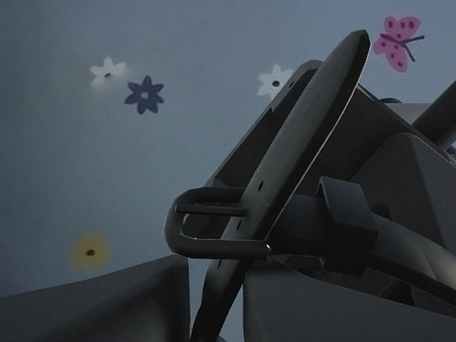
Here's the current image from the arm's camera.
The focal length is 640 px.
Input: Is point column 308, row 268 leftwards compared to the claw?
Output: no
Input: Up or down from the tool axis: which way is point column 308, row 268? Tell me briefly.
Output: You'd move down.
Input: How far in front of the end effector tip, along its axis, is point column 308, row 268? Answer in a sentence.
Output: The axial distance from the jaws to point column 308, row 268 is 6.1 centimetres.
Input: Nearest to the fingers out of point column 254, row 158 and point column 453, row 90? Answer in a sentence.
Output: Of point column 254, row 158 and point column 453, row 90, the one with less distance to the fingertips is point column 254, row 158.
